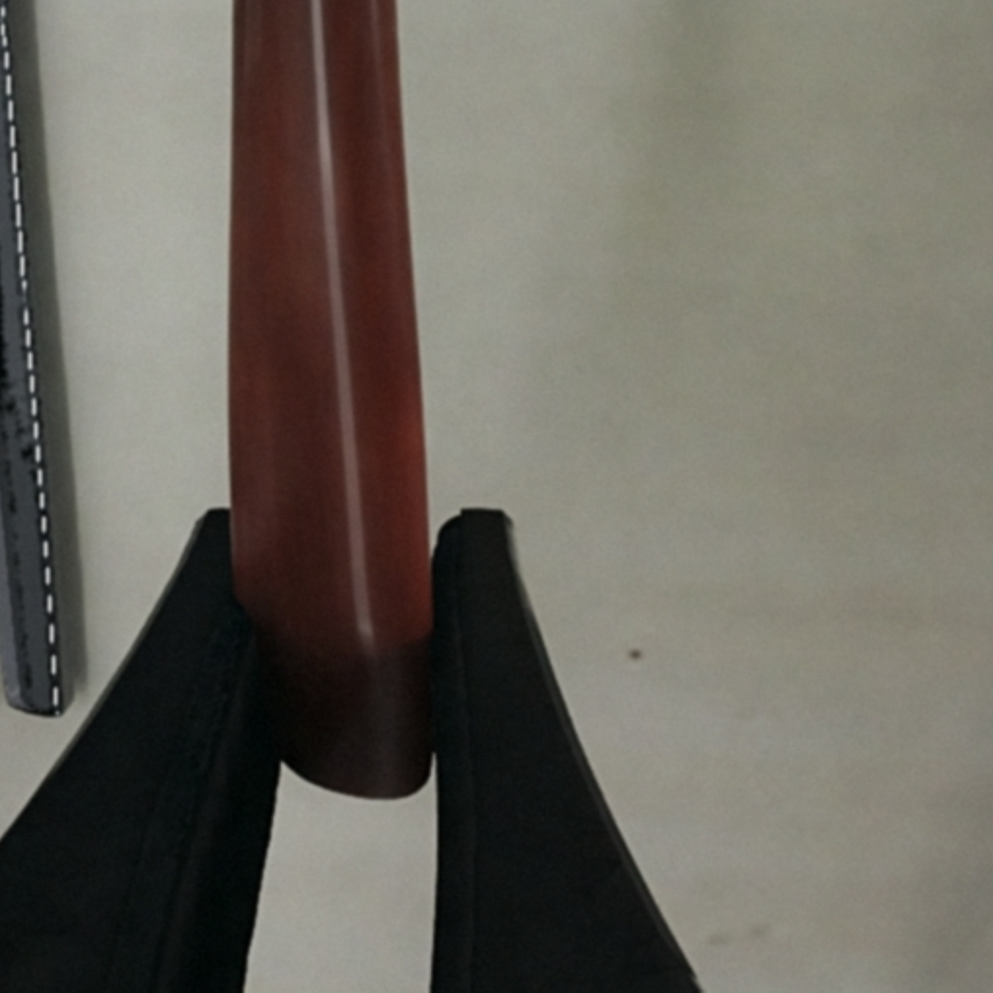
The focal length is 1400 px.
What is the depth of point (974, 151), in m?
0.18
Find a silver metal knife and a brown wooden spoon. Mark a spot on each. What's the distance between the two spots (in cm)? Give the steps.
Silver metal knife: at (22, 488), depth ≈ 20.5 cm
Brown wooden spoon: at (324, 375), depth ≈ 9.3 cm
Gap across the image ≈ 5.9 cm
Depth gap = 20.5 - 9.3 = 11.2 cm
Total distance = √(gap across the image² + depth gap²) = √(5.9² + 11.2²) = 12.7 cm
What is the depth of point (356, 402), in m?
0.09
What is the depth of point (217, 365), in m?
0.20
